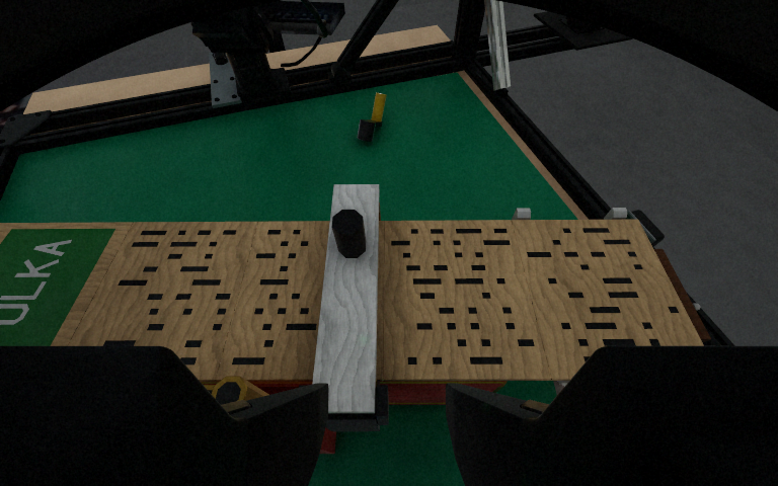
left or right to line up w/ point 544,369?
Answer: That's right.
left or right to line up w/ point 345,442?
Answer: That's left.
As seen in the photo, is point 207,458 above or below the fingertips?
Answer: In the photo, point 207,458 is below the fingertips.
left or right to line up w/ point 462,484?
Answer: That's right.
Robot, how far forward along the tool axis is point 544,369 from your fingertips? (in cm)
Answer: 8.5 cm more.
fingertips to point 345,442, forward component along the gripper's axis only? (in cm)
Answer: Approximately 20.0 cm.
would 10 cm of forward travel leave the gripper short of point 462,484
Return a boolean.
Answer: True
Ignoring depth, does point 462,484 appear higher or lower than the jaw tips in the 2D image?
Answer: Point 462,484 is lower in the 2D image.
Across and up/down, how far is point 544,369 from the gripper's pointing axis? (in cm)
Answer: Go 8.7 cm right and 1.2 cm down.
